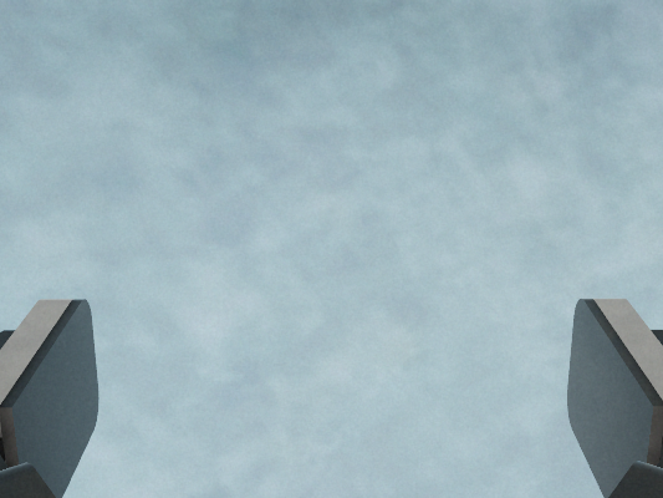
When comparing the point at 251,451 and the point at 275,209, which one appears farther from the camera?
the point at 251,451

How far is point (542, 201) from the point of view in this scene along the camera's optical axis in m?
0.240

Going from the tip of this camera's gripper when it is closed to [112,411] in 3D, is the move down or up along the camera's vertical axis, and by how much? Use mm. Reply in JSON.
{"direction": "down", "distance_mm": 28}

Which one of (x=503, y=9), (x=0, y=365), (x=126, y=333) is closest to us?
(x=0, y=365)

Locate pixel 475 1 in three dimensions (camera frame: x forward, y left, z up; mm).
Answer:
(224, -34, 58)

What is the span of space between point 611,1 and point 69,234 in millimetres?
144

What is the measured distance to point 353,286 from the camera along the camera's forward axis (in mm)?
248

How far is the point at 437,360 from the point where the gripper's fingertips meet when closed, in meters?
0.106

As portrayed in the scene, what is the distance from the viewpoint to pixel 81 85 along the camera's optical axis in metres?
0.231

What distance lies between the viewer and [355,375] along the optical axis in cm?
25.7

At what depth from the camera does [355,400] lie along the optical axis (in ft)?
0.850

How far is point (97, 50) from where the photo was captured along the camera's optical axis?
228 millimetres

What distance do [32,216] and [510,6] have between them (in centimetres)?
12.8

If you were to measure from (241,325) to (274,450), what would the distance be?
3.8 centimetres

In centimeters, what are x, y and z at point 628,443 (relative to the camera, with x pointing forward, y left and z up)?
(12.2, -3.8, -2.5)

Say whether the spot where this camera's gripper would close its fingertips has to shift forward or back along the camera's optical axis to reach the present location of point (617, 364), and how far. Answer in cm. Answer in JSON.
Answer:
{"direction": "back", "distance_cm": 2.7}

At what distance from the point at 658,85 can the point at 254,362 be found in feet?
0.406

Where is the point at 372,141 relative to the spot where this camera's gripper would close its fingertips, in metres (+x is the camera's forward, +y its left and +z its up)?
(0.081, -0.010, 0.042)

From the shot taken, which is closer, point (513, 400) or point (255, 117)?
point (255, 117)

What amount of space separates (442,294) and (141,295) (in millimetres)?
78

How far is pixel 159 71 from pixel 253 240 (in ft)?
0.156

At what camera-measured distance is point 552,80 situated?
0.230 m

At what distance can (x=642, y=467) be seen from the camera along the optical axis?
0.295ft

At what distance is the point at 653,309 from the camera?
0.250 metres

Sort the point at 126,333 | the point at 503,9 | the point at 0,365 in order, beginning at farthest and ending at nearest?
the point at 126,333
the point at 503,9
the point at 0,365

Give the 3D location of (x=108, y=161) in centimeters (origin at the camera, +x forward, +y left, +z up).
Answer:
(23.7, 5.5, 2.2)
